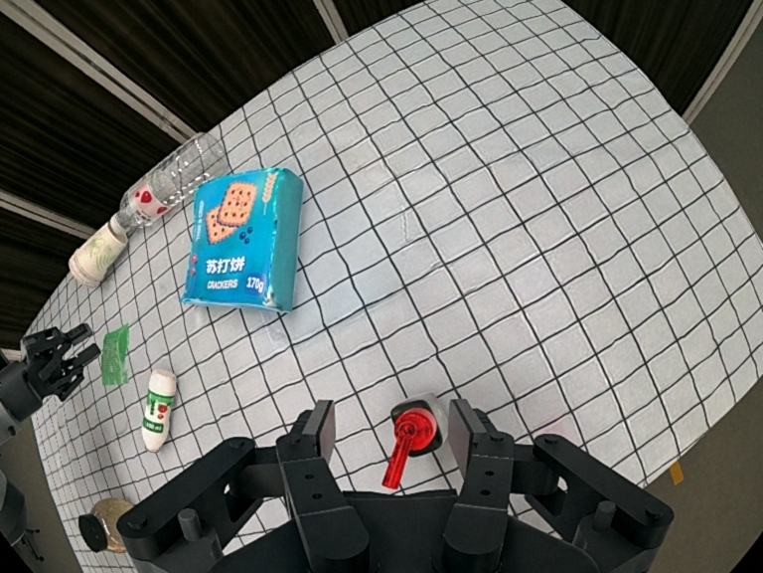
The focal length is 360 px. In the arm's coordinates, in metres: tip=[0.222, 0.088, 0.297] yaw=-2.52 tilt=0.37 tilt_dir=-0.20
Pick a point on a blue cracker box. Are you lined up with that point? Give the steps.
Blue cracker box: pixel (244, 228)
Where the gripper would land: (437, 385)
Error right in the image ≈ -0.201 m
Error up in the image ≈ 0.165 m
Image right, in the arm's axes = (cos(yaw), sin(yaw)) = (cos(-2.52), sin(-2.52)) = (-0.813, -0.582)
Image up, in the arm's axes = (-sin(yaw), cos(yaw)) = (0.582, -0.813)
Move = error right × image right + error up × image up = -0.201 × (-0.813, -0.582) + 0.165 × (0.582, -0.813) = (0.259, -0.017) m
Goal = tip + move = (0.222, 0.088) + (0.259, -0.017) = (0.481, 0.071) m
Distance to move = √(0.259² + (-0.017)²) = 0.260 m
Lined up (within 0.02 m)? 0.260 ≥ 0.02, so no
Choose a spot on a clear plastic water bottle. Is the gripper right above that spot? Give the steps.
Clear plastic water bottle: pixel (184, 172)
Where the gripper would land: (437, 385)
Error right in the image ≈ -0.320 m
Error up in the image ≈ 0.261 m
Image right, in the arm's axes = (cos(yaw), sin(yaw)) = (cos(-2.52), sin(-2.52)) = (-0.813, -0.582)
Image up, in the arm's axes = (-sin(yaw), cos(yaw)) = (0.582, -0.813)
Move = error right × image right + error up × image up = -0.320 × (-0.813, -0.582) + 0.261 × (0.582, -0.813) = (0.412, -0.026) m
Goal = tip + move = (0.222, 0.088) + (0.412, -0.026) = (0.634, 0.062) m
Distance to move = √(0.412² + (-0.026)²) = 0.413 m
Lined up (within 0.02 m)? 0.413 ≥ 0.02, so no
